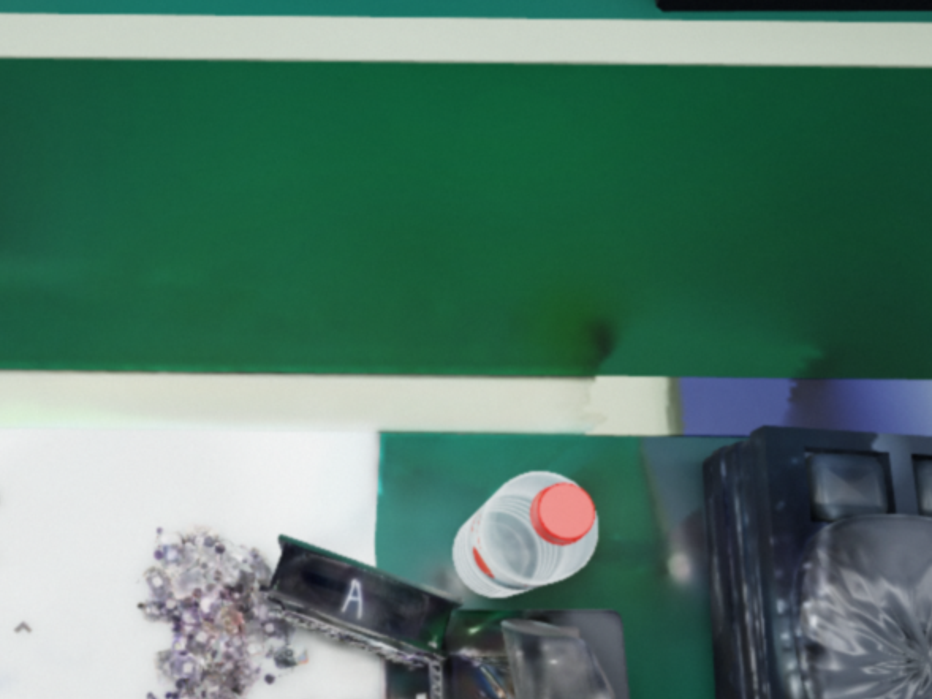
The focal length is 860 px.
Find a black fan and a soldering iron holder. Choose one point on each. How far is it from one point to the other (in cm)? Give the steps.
Black fan: pixel (318, 596), depth ≈ 53.8 cm
Soldering iron holder: pixel (557, 688), depth ≈ 49.4 cm
Offset in the image plane ≈ 14.4 cm
Depth offset = 53.8 - 49.4 = 4.4 cm
Total distance = √(offset in the image plane² + depth offset²) = √(14.4² + 4.4²) = 15.1 cm
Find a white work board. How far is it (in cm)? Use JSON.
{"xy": [62, 483], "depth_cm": 67.4}
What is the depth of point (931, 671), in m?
0.51
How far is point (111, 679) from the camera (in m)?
0.63
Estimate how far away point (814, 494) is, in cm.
56.7
